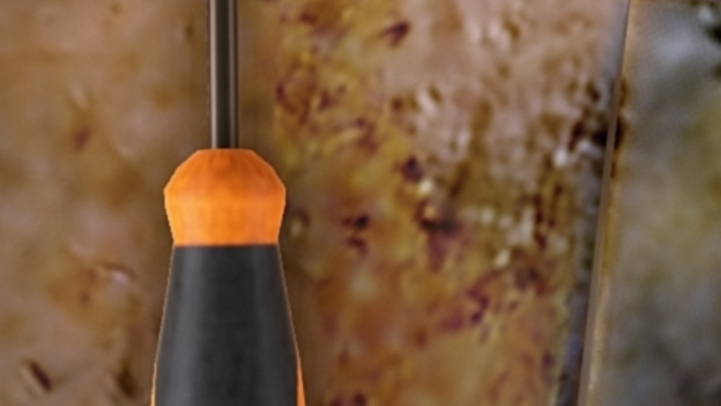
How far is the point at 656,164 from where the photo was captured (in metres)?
0.196

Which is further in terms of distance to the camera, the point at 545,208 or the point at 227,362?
the point at 545,208

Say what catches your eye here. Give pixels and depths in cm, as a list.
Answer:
- wide chisel (689, 216): 19.6 cm

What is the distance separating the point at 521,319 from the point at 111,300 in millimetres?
80

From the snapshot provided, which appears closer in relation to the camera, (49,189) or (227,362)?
(227,362)

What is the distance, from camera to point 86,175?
0.195 m

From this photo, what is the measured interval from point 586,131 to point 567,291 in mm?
32

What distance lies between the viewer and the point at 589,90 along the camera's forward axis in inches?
7.92

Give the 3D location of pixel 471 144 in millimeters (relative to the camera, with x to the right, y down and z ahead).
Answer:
(22, -11, 200)

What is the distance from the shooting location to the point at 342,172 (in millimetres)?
198

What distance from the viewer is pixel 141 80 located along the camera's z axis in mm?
195

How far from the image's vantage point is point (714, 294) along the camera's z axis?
0.195 metres

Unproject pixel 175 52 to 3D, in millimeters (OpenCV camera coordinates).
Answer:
(-36, -29, 196)

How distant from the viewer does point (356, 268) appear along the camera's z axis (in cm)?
19.9

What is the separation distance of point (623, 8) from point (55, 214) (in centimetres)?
11.7

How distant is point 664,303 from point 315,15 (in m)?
0.086

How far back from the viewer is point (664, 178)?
0.644 feet

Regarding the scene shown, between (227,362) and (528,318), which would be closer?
(227,362)
